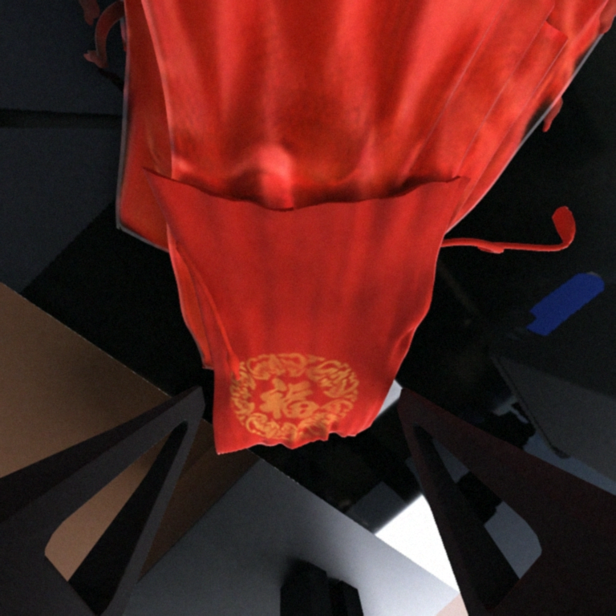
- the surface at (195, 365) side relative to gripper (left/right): left
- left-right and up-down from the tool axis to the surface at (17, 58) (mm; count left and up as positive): (110, 141)
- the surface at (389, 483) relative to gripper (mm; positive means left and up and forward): (-59, -85, 8)
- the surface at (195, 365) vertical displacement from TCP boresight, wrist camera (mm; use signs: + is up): 10
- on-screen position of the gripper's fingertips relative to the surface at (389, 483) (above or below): above
